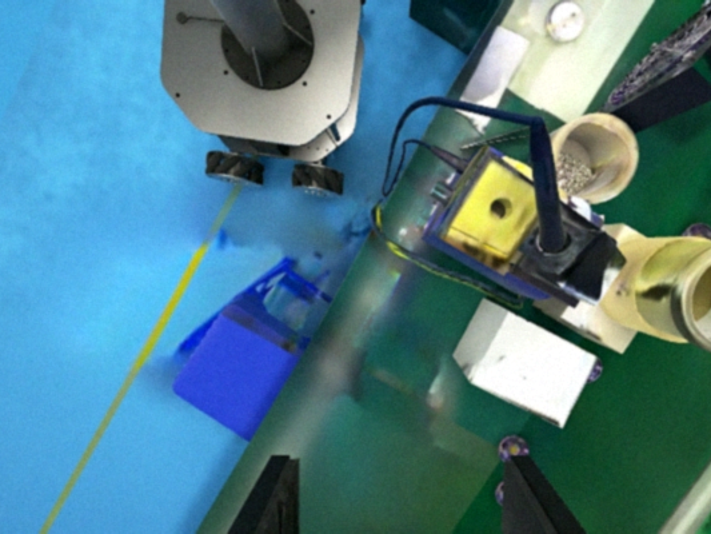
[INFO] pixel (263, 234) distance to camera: 115.0 cm.
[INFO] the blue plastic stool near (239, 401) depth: 72.2 cm.
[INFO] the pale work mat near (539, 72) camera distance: 32.6 cm.
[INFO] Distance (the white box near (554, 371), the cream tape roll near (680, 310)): 13.0 cm.
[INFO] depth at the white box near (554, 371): 28.3 cm.
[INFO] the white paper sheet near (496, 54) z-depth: 32.8 cm.
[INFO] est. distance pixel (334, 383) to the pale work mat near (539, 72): 50.5 cm.
